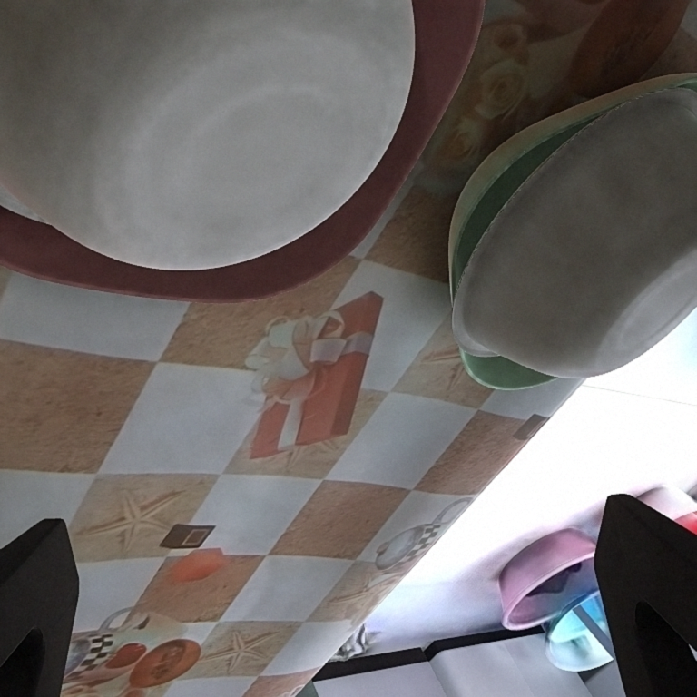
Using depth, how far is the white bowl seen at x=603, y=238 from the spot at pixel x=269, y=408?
168mm
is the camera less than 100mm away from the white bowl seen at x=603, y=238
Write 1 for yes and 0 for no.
0
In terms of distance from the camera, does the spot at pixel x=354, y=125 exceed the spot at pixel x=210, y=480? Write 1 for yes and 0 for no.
0
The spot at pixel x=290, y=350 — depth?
336mm
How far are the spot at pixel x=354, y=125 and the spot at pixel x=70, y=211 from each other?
69mm
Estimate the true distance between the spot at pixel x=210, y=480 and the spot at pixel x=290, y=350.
86mm
